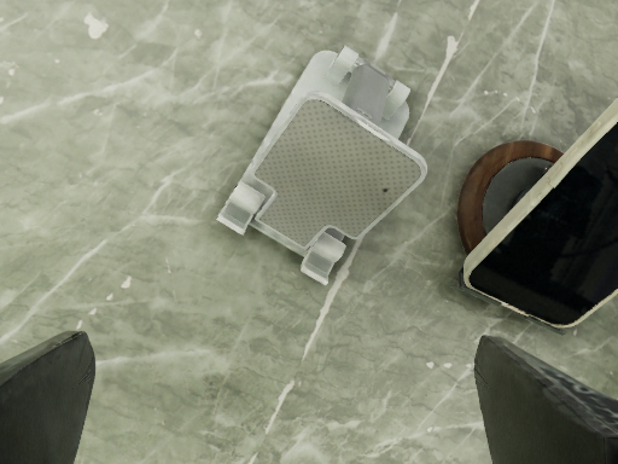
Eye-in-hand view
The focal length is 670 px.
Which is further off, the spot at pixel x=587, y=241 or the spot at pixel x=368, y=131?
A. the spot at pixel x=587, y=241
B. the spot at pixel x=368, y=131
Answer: A
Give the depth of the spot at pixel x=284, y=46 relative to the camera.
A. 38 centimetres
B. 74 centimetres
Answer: A
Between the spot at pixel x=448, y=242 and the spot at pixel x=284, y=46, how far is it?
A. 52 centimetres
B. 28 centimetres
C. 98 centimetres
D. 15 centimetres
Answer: D
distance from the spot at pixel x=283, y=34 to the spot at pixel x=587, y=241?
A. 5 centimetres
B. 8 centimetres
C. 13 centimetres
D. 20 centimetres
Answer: D
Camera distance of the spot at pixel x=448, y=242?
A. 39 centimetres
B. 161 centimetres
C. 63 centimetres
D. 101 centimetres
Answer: A
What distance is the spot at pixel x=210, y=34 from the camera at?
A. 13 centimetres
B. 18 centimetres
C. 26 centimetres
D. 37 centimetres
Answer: D
